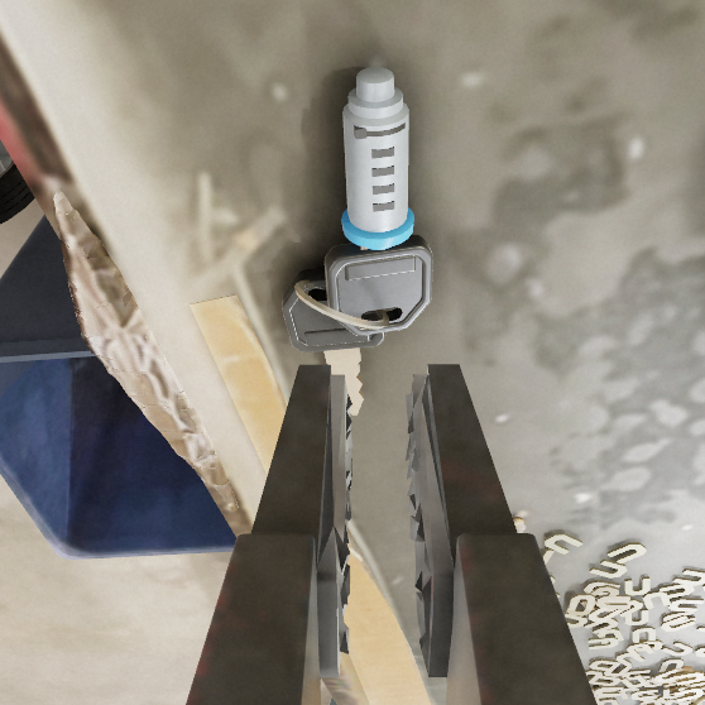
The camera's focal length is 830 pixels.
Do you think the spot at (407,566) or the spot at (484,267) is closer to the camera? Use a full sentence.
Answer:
Between the spot at (407,566) and the spot at (484,267), the lens is nearest to the spot at (484,267).
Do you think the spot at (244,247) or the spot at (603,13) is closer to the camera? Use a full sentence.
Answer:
Between the spot at (244,247) and the spot at (603,13), the lens is nearest to the spot at (603,13).
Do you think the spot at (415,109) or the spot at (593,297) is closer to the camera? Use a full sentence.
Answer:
Between the spot at (415,109) and the spot at (593,297), the lens is nearest to the spot at (415,109).
